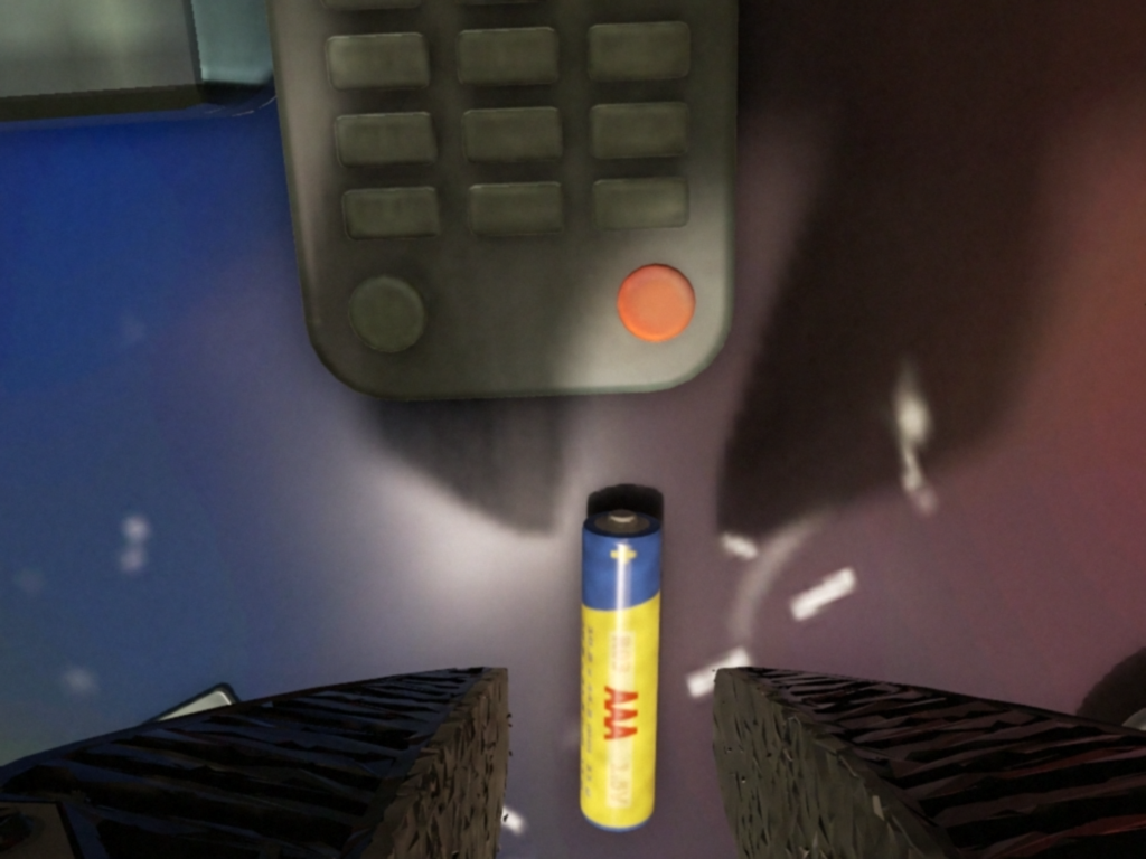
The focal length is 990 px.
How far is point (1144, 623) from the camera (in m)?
0.138
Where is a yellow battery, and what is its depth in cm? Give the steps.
Location: (610, 763)
Edges: (618, 831), (622, 508)
Span in the image = √((622 − 618)² + (831 − 508)²) = 323 px
Real span ≈ 4.5 cm
Depth = focal length × real span / span in the image = 990 × 4.5 / 323 = 13.8 cm
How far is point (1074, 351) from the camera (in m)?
0.128
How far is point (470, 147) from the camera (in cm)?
10.2
